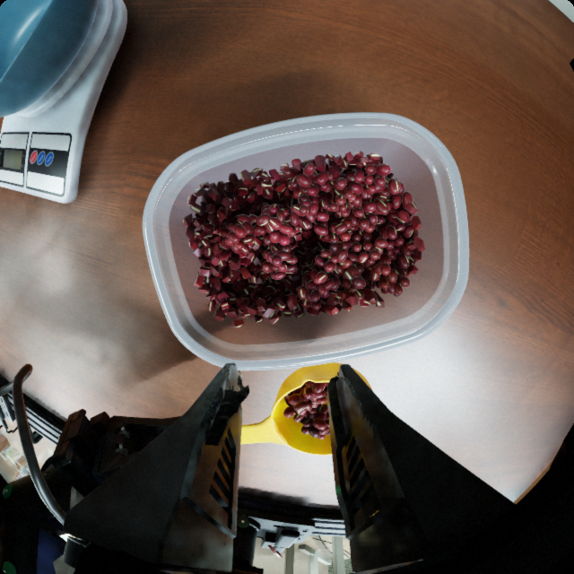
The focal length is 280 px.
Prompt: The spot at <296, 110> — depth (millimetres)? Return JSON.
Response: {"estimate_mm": 169}

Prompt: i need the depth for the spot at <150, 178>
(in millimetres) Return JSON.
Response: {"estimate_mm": 186}

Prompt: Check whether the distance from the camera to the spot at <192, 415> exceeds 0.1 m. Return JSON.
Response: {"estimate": false}

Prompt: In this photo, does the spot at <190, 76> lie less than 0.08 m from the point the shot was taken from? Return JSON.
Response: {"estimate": false}

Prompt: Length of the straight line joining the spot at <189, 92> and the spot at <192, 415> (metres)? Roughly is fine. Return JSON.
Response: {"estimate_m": 0.21}

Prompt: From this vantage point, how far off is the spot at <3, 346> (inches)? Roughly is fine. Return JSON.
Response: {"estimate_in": 10}

